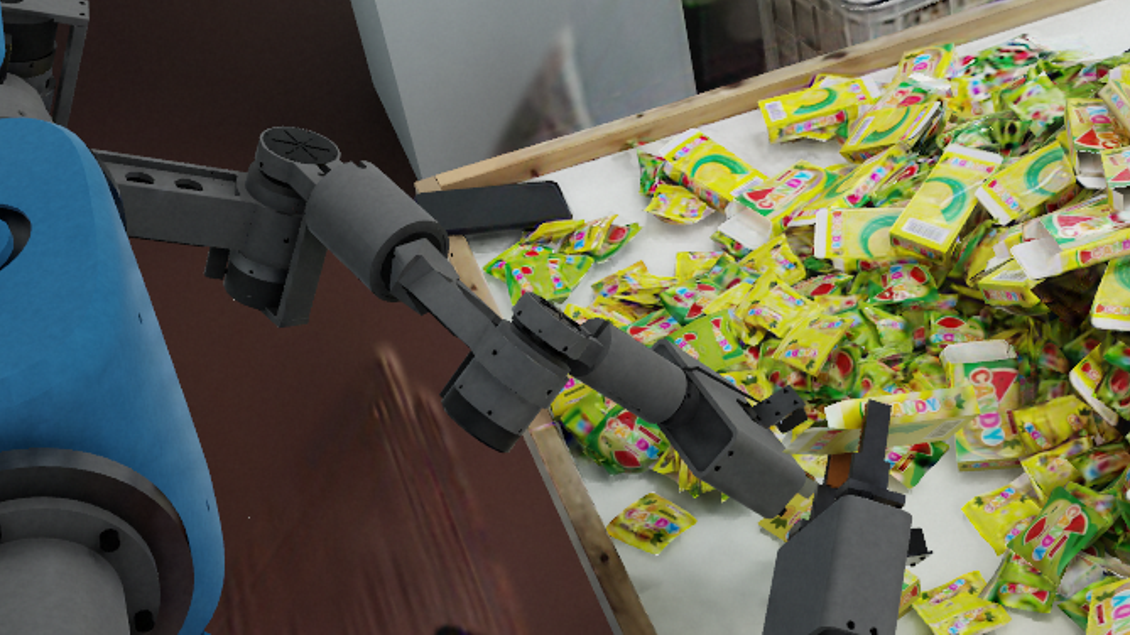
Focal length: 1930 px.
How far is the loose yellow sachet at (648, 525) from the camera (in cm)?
167.3
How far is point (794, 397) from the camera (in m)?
1.475
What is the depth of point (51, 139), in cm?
116.9
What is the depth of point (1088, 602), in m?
1.423
